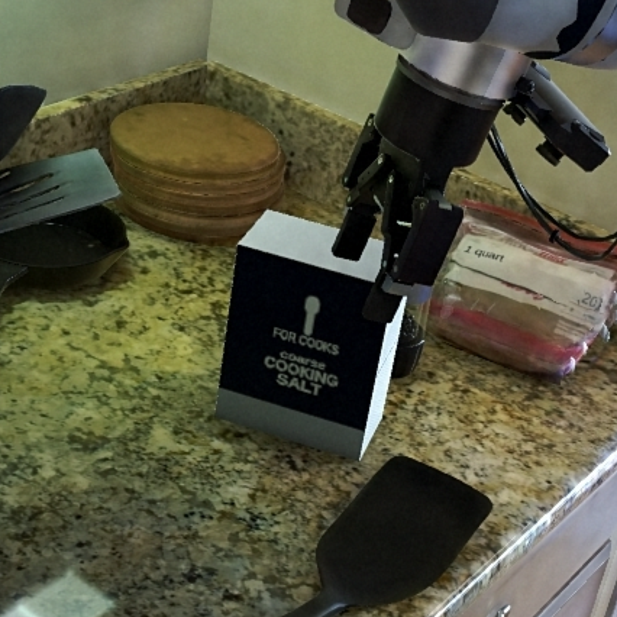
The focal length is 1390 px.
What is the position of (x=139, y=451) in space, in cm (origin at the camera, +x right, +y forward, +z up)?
(-13.5, 111.2, -11.4)

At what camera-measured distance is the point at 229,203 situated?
140.8 cm

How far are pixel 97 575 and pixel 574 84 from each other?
2.203 ft

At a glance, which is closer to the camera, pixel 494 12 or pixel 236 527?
pixel 494 12

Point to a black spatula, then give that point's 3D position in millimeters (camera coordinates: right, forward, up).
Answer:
(380,546), at (54, 1045, -179)

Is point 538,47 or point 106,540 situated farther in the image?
point 106,540

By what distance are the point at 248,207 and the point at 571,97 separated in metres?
0.341

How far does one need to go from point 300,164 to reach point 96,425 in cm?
51.3

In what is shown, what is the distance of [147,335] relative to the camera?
4.146 ft

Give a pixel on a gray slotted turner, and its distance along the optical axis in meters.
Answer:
(89,178), 1.032 meters

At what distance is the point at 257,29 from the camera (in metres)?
1.552

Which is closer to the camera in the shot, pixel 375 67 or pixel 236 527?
pixel 236 527

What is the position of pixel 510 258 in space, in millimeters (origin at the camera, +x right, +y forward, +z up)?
(193, 1329, 48)

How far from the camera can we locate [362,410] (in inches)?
44.03

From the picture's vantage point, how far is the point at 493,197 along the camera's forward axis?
55.38 inches

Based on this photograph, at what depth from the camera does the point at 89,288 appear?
1.320 metres

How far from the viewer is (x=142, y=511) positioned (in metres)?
1.048

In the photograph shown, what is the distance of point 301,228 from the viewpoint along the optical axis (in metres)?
1.124

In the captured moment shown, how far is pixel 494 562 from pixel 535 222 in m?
0.417
